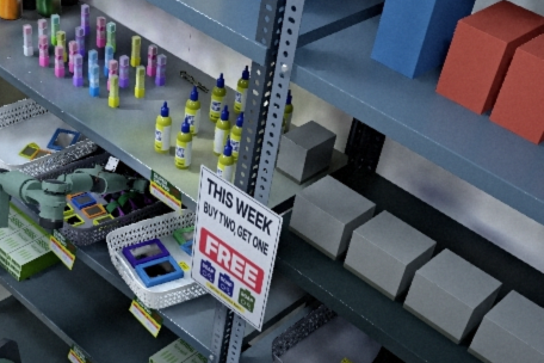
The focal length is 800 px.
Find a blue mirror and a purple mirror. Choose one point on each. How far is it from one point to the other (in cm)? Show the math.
Blue mirror: at (159, 272), depth ≈ 199.6 cm
Purple mirror: at (142, 250), depth ≈ 205.4 cm
Difference in the image plane ≈ 7.6 cm
Depth difference = 205.4 - 199.6 = 5.8 cm
Total distance = sqrt(difference in the image plane^2 + depth difference^2) = sqrt(7.6^2 + 5.8^2) = 9.6 cm
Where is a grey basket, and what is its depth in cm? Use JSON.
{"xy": [341, 349], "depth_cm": 190.0}
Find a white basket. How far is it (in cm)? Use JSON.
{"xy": [158, 300], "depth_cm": 188.8}
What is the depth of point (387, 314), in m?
1.449
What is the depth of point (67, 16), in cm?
213.3
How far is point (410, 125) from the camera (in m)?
1.193
